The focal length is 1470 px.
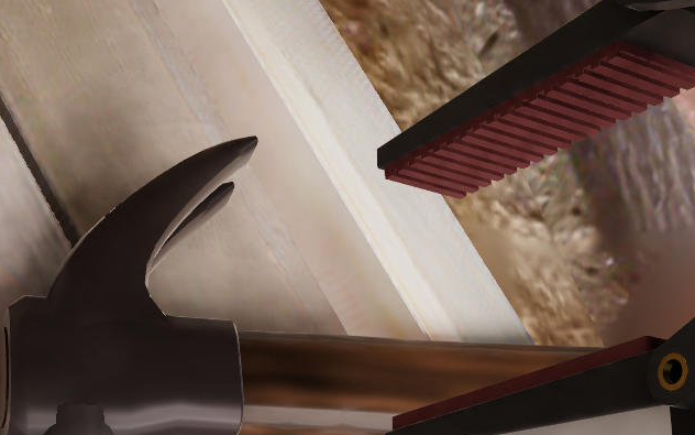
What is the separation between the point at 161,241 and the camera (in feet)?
1.198

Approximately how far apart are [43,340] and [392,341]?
0.090 metres

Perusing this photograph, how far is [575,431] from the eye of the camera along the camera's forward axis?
26.7 centimetres

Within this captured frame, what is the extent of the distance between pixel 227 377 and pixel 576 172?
54.05 inches

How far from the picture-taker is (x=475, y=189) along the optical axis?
326 mm

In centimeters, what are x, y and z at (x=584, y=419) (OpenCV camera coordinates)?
(4.1, 3.5, 25.6)

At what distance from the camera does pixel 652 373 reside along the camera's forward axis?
0.238m

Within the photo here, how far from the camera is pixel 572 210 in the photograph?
5.576 ft

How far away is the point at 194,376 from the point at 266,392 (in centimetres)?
1.9

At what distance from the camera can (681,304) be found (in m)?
1.596

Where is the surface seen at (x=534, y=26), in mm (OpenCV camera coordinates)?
(217, -221, 1728)

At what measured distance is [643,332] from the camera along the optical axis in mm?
1633

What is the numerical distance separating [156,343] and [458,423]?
9.5 cm

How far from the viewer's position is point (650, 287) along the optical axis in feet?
5.325

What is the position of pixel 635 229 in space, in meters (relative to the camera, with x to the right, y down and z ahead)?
(0.314, 0.013, 1.634)

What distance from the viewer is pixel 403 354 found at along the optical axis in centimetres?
37.3
